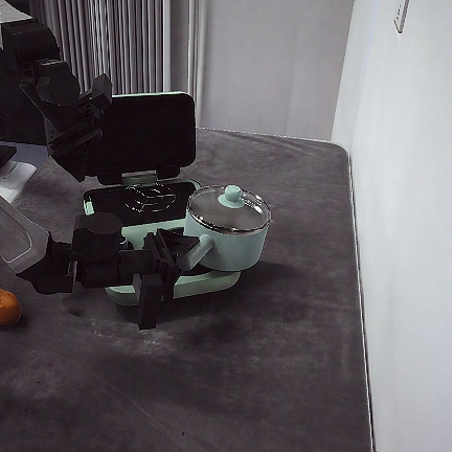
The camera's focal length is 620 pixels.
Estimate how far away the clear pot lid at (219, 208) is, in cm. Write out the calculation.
True span ≈ 15.7 cm
Endpoints: (189, 208), (269, 208)
Span in the image = 269 - 189 = 80 px
Distance from the camera = focal length * true span / span in the image = 620 * 15.7 / 80 = 121.7 cm
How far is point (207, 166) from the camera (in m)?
1.59
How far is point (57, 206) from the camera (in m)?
1.39
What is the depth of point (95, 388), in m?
0.99
